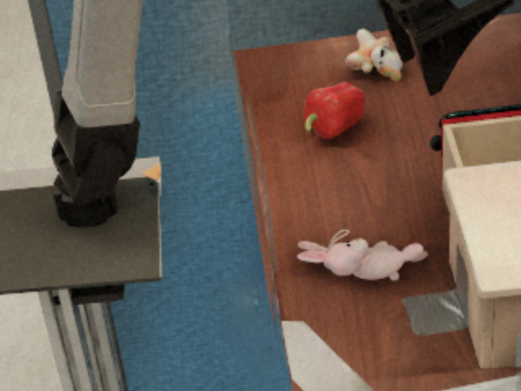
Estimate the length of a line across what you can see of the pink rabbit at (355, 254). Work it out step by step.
Real size ~ 10.1 cm
Edge pixels: (297, 245), (405, 262)
Size in the image = sqrt((405 - 297)**2 + (262 - 245)**2) = 109 px
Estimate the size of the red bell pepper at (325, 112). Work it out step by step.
Real size ~ 6.7 cm
Edge pixels: (304, 118), (364, 103)
Size in the image = sqrt((364 - 304)**2 + (118 - 103)**2) = 62 px
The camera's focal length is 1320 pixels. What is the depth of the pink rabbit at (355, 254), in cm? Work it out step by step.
Distance = focal length * real size / size in the image = 1320 * 10.1 / 109 = 122.3 cm
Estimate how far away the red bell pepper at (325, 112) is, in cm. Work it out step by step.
Distance = focal length * real size / size in the image = 1320 * 6.7 / 62 = 142.6 cm
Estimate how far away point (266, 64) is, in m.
1.497
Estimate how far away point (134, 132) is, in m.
1.230
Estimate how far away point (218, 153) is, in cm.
168.5
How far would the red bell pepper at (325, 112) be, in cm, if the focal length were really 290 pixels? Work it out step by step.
Distance = focal length * real size / size in the image = 290 * 6.7 / 62 = 31.3 cm
